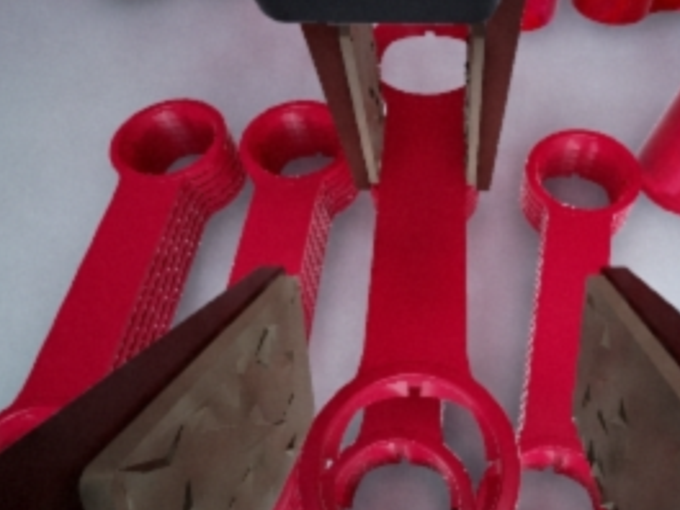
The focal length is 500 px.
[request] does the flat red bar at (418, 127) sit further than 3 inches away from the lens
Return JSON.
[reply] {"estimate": true}
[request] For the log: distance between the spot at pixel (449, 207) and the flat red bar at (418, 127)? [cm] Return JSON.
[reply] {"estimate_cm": 2.7}
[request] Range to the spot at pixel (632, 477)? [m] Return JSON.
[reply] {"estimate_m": 0.040}
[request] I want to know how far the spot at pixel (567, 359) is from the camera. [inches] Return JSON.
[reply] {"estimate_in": 5.0}
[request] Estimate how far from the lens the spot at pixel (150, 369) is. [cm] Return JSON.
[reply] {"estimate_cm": 4.5}
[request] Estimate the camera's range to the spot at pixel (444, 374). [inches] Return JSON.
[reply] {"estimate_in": 3.6}
